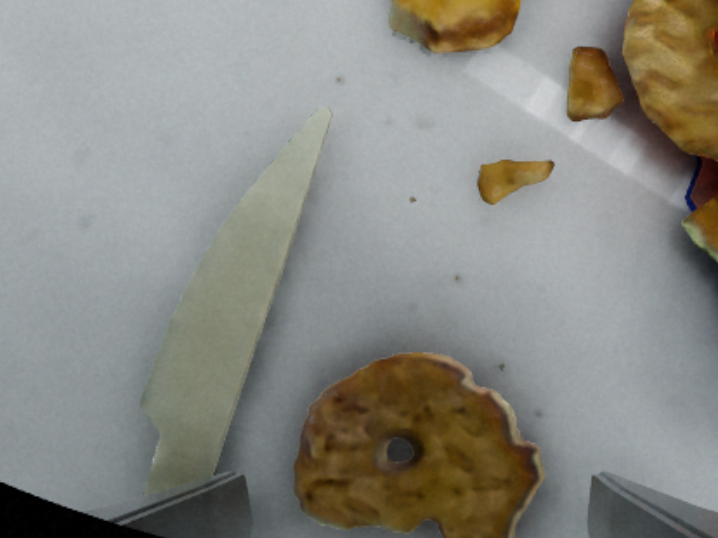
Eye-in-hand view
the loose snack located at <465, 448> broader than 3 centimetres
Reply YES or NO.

YES

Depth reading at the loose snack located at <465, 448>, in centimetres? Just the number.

14

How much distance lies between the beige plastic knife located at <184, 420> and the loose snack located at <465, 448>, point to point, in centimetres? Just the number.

5

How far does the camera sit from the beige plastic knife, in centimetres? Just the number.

14

